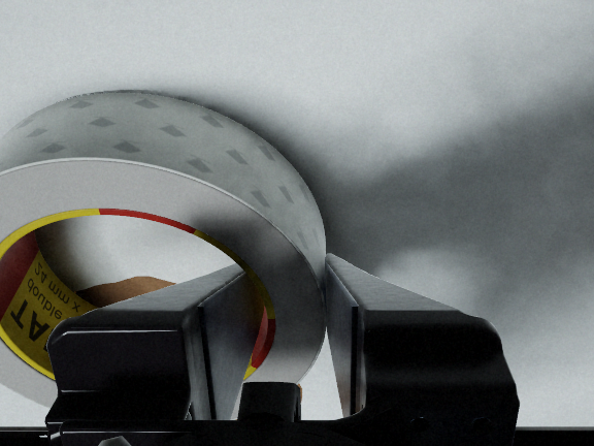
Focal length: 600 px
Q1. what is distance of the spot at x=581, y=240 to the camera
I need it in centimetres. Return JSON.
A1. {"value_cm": 20.2}

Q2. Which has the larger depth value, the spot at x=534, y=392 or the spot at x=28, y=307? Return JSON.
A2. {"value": "spot at x=534, y=392"}

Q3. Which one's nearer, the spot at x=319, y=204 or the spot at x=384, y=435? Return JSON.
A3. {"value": "spot at x=384, y=435"}

